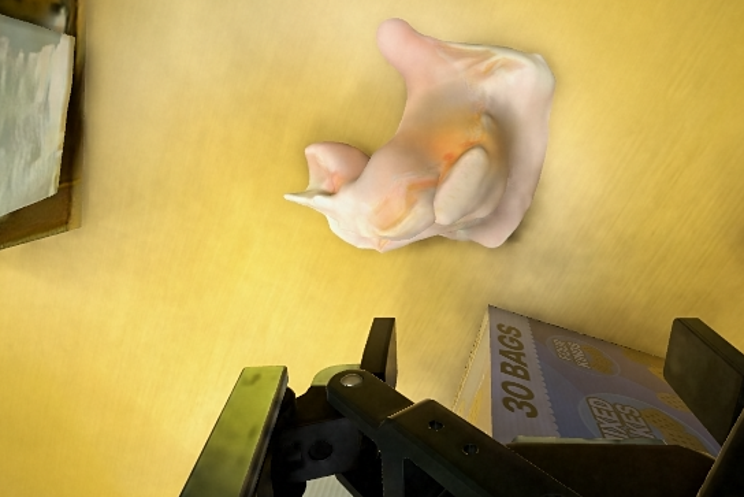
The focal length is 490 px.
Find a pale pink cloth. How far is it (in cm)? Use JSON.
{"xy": [421, 190], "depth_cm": 34.0}
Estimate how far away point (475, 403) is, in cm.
38.4
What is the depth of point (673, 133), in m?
0.419
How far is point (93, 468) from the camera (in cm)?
59.9
